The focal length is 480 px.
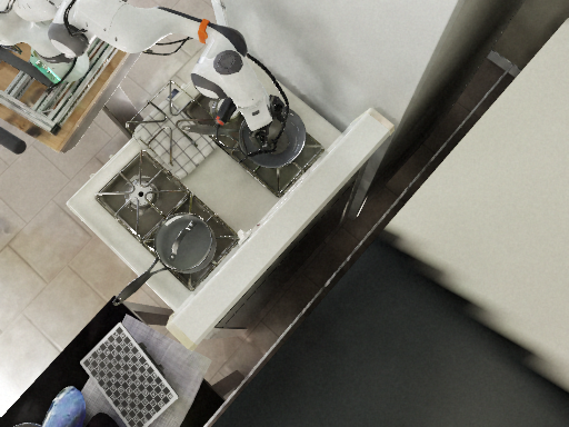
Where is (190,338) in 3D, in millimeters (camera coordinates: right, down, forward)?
(-223, 297, 1143)

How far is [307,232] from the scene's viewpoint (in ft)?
5.379

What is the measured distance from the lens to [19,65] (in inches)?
70.56

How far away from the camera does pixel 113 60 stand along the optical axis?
1.833 m

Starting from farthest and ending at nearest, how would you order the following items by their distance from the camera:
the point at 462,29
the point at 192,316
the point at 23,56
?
1. the point at 23,56
2. the point at 192,316
3. the point at 462,29

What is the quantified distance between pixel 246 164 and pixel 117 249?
0.479 metres

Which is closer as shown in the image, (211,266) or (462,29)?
(462,29)

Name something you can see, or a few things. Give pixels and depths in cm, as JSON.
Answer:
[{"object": "black saucepan", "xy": [123, 294], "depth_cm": 130.1}, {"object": "checkered calibration board", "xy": [117, 365], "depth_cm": 152.3}]

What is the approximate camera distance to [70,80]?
5.747 ft

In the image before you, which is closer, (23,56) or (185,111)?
(185,111)

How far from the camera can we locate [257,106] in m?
1.236

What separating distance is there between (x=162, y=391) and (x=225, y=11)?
1213mm

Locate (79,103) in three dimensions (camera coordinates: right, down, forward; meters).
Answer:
(-0.766, -0.409, 1.796)

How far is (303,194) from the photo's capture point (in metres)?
1.217

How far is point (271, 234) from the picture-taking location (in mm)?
1196

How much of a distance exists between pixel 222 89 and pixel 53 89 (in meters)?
0.914

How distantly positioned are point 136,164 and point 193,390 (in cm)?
75.0

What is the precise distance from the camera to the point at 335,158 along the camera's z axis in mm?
1237
